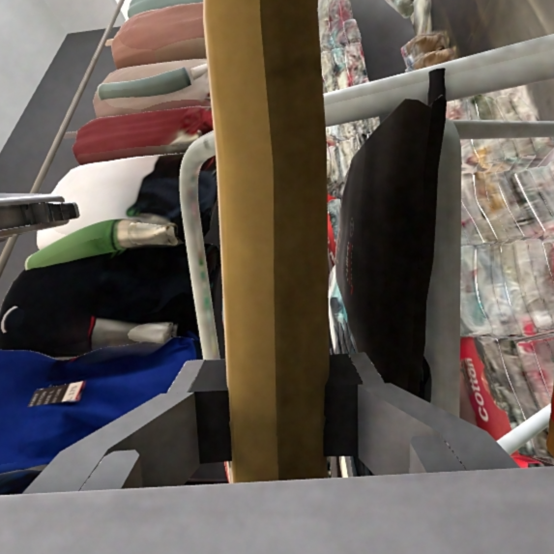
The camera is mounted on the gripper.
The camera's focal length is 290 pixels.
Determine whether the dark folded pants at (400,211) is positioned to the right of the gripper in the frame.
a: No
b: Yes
b
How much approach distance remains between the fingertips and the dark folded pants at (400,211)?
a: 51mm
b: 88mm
b
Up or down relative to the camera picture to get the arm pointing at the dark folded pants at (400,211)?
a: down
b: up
b
